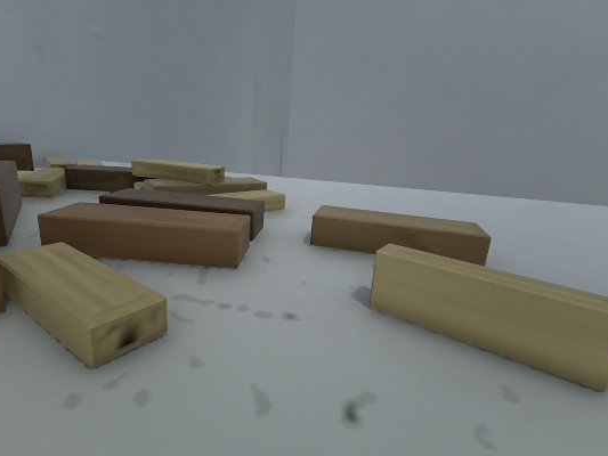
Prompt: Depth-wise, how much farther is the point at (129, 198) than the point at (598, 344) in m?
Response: 0.074

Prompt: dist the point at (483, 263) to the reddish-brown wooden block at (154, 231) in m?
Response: 0.117

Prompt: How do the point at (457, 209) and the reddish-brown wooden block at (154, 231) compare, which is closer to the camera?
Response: reddish-brown wooden block at (154, 231)

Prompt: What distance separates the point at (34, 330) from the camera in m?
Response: 0.076

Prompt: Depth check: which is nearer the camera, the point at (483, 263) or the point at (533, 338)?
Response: point at (533, 338)

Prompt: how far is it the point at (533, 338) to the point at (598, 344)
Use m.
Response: 0.011

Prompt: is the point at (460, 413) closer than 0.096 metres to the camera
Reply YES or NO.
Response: YES.

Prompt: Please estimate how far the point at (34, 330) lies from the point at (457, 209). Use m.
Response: 0.242

